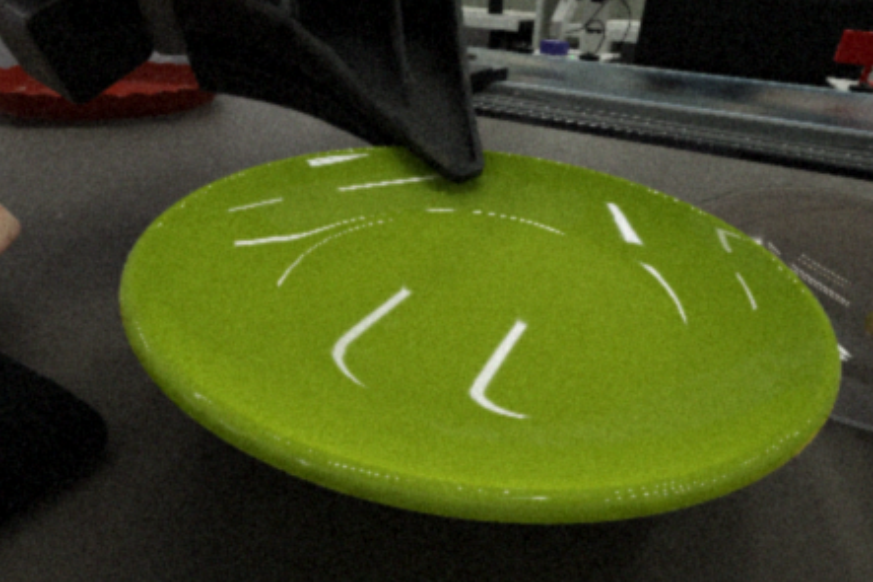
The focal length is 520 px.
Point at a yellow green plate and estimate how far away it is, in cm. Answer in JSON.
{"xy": [560, 296], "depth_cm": 13.4}
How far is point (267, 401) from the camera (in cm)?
8.1
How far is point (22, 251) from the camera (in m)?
0.20
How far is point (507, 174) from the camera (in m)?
0.19
